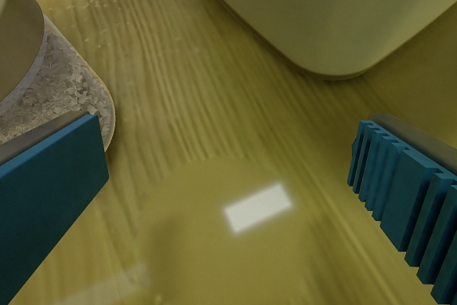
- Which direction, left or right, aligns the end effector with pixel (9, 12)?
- Left
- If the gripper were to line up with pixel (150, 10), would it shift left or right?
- Left
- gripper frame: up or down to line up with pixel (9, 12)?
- Up
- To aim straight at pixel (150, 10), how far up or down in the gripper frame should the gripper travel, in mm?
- Up by 47 mm
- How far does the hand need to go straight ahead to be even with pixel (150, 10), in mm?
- 178 mm
